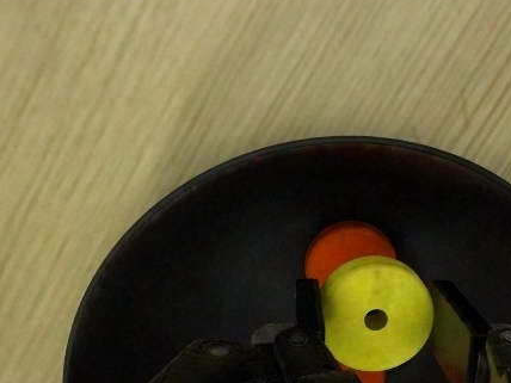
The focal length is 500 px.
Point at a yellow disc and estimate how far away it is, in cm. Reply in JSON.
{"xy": [349, 316], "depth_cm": 15.8}
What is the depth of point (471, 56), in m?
0.197
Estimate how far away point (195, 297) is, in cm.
20.9
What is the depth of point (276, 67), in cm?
19.4
